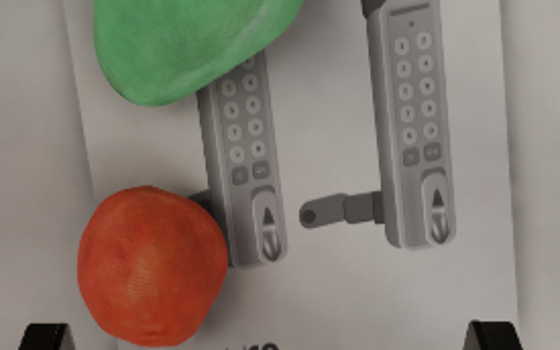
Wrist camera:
Compute the depth of the red-orange lumpy ball @ (159, 275) in camera coordinates. No need to be exact.
=> Looks like 0.25 m.
depth of the spot at pixel (218, 102)
No need to be exact.
=> That's 0.28 m.
how far away is the green lumpy toy @ (165, 25) from the camera in this shot
No need to be exact.
=> Estimated at 0.22 m.
What's the distance between the spot at pixel (174, 294) and the green lumpy toy @ (165, 25)? No need to be exact.
=> My estimate is 0.08 m.
Of the spot at pixel (174, 294) and the spot at pixel (339, 342), which one is farther from the camera?
=> The spot at pixel (339, 342).
The spot at pixel (361, 178): less than 0.4 m from camera? Answer yes or no.
=> Yes.
how far is it the red-orange lumpy ball @ (159, 275) to the spot at pixel (361, 178)
No need to be exact.
=> Around 0.09 m, point to point.
The spot at pixel (56, 149) — depth? No need to be exact.
=> Estimated at 0.29 m.
